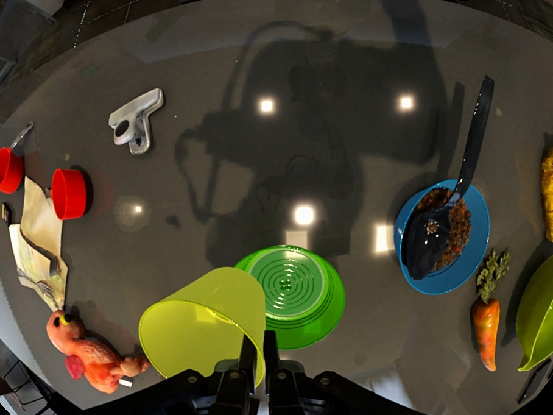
gripper tip distance to the red measuring cup at pixel column 70, row 197 ... 29 centimetres
the orange carrot in-plane gripper correction ... 29 centimetres right, then 10 centimetres down
distance, fingertips to the spoon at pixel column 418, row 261 ... 19 centimetres
jaw tip to the blue round bowl at pixel column 458, row 271 distance ... 23 centimetres
